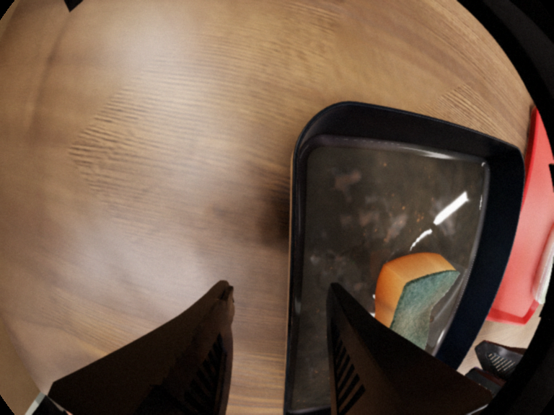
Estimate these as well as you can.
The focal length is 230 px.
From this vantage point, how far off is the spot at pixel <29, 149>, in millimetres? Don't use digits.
ninety-one millimetres
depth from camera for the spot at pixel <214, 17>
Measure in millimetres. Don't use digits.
ninety-six millimetres
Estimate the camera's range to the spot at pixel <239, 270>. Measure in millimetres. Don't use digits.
one hundred thirty-one millimetres
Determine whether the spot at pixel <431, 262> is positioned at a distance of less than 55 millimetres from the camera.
no
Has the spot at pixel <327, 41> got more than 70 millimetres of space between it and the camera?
yes
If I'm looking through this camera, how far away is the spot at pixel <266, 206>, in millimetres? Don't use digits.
one hundred twenty-four millimetres
